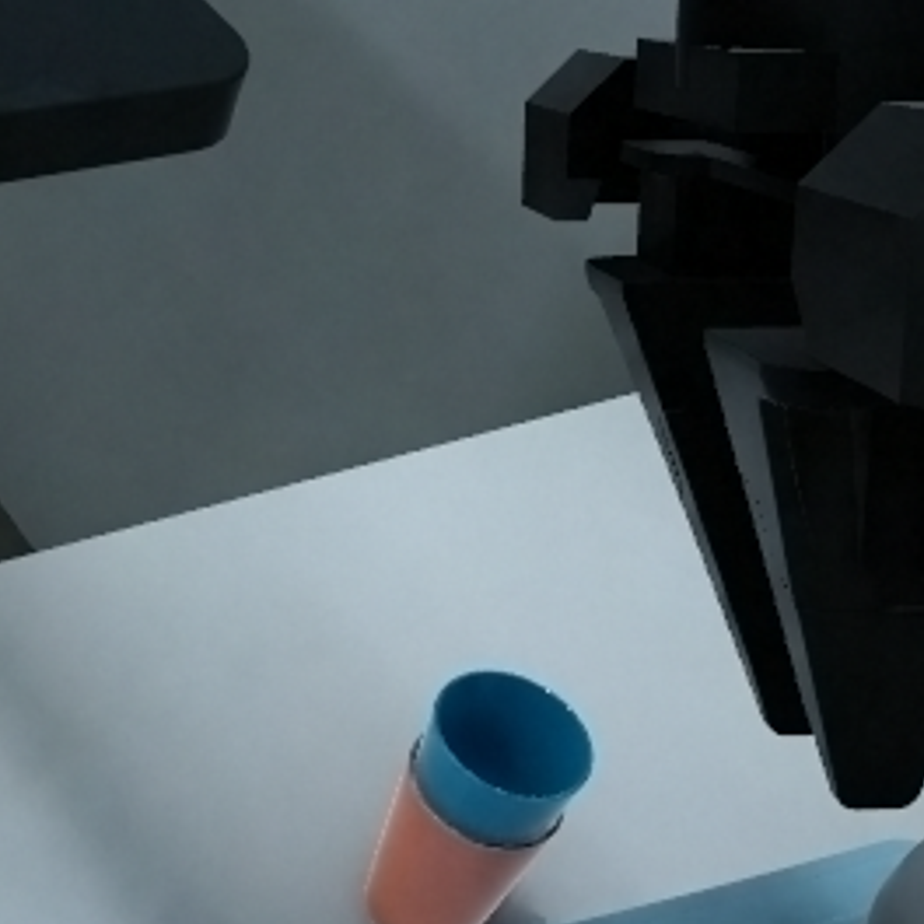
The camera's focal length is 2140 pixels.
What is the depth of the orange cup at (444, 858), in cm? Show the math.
Actual size ~ 3.5 cm
Opposite edges: (385, 825), (507, 895)
Size in the image = sqrt((507 - 385)**2 + (895 - 825)**2) = 141 px
Depth = focal length * actual size / size in the image = 2140 * 3.5 / 141 = 53.1 cm
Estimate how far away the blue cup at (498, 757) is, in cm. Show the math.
Actual size ~ 3.8 cm
Opposite edges: (427, 722), (573, 795)
Size in the image = sqrt((573 - 427)**2 + (795 - 722)**2) = 163 px
Depth = focal length * actual size / size in the image = 2140 * 3.8 / 163 = 49.9 cm
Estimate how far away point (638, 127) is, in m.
0.380
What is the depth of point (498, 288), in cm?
109.6
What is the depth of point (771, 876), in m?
0.467
